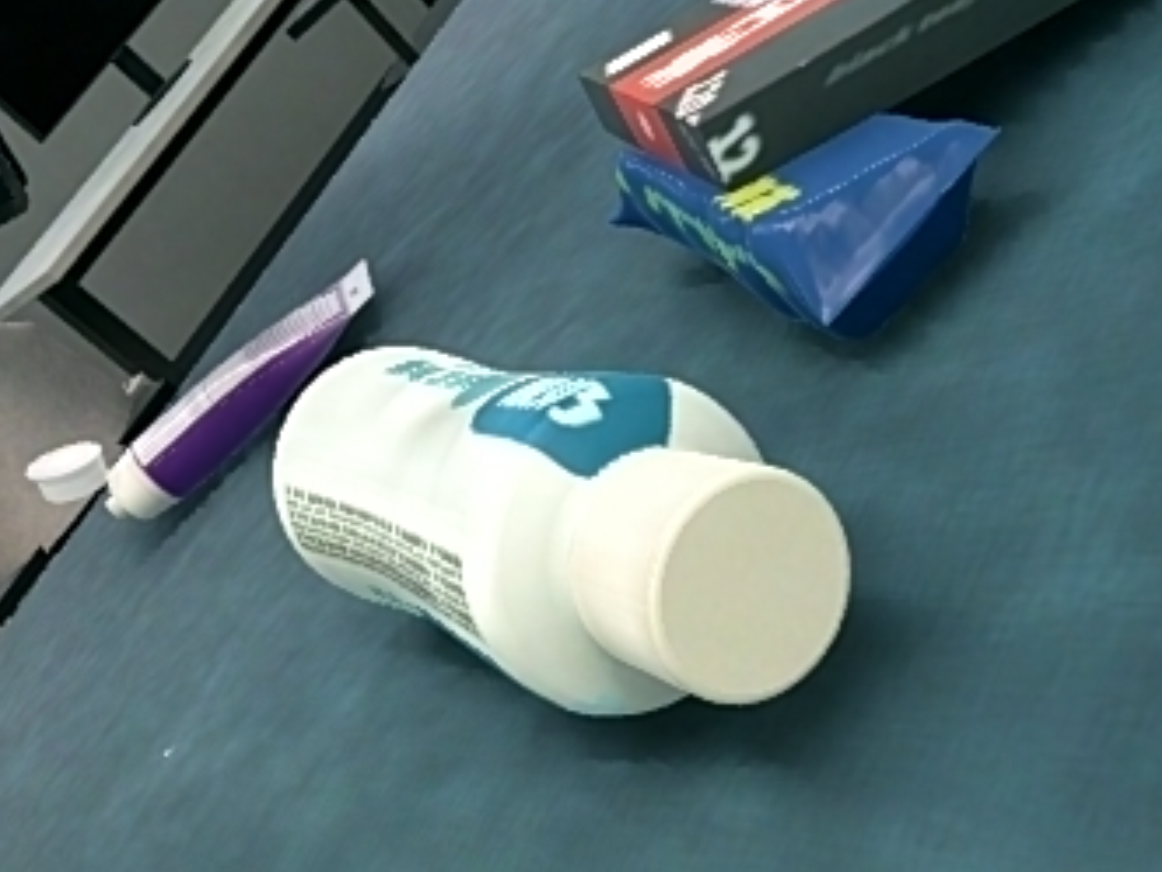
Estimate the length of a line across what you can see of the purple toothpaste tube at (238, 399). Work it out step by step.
Real size ≈ 13.0 cm
Edge pixels: (148, 479), (370, 282)
Size in pixels = √((370 - 148)² + (479 - 282)²) = 297 px
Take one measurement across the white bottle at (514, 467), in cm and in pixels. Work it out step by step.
Real size ≈ 5.2 cm
Edge pixels: (458, 637), (545, 374)
Size in pixels = √((545 - 458)² + (637 - 374)²) = 277 px
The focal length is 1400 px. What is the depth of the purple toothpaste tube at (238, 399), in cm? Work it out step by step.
Distance = focal length · real size / size in pixels = 1400 · 13.0 / 297 = 61.3 cm
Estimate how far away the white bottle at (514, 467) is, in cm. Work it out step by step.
Distance = focal length · real size / size in pixels = 1400 · 5.2 / 277 = 26.3 cm
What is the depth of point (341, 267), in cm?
70.3
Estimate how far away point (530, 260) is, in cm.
49.7
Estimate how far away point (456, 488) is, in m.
0.25
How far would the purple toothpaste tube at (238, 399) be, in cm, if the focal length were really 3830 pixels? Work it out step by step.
Distance = focal length · real size / size in pixels = 3830 · 13.0 / 297 = 167.6 cm
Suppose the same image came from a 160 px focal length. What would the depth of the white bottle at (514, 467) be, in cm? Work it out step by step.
Distance = focal length · real size / size in pixels = 160 · 5.2 / 277 = 3.0 cm
